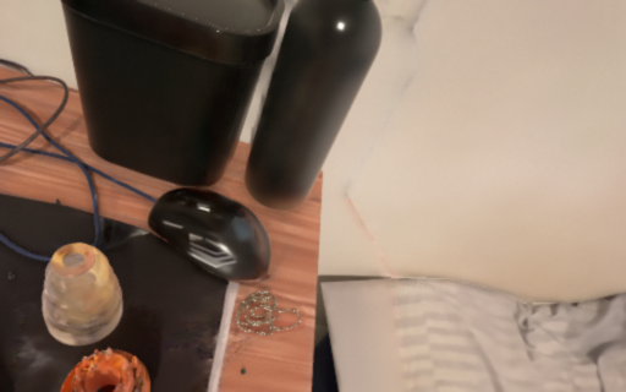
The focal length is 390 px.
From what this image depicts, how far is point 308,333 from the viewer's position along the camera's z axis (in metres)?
0.363

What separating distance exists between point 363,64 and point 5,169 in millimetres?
348

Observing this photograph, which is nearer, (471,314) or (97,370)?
(97,370)

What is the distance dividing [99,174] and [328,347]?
0.536m

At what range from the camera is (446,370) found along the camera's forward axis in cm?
62.8

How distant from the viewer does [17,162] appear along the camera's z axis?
37.8 centimetres

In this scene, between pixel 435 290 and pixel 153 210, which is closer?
pixel 153 210

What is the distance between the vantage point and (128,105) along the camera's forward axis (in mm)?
349

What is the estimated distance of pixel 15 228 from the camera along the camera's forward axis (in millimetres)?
333

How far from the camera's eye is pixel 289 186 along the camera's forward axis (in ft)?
1.360

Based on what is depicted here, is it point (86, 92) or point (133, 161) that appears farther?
point (133, 161)

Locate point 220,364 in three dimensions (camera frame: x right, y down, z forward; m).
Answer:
(-0.076, 0.139, 0.319)

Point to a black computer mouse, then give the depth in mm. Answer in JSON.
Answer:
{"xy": [207, 218], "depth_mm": 357}

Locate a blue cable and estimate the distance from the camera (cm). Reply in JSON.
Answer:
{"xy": [93, 196], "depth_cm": 37.2}

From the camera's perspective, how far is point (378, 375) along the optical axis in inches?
23.66

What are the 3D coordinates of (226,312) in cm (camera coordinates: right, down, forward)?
(-7.8, 10.5, 34.9)

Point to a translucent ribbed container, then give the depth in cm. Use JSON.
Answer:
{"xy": [87, 279], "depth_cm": 25.0}

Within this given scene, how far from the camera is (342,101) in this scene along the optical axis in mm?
343

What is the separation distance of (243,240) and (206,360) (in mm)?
105

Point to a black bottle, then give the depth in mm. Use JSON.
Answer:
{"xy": [344, 33], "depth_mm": 297}

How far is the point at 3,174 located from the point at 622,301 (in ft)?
3.150
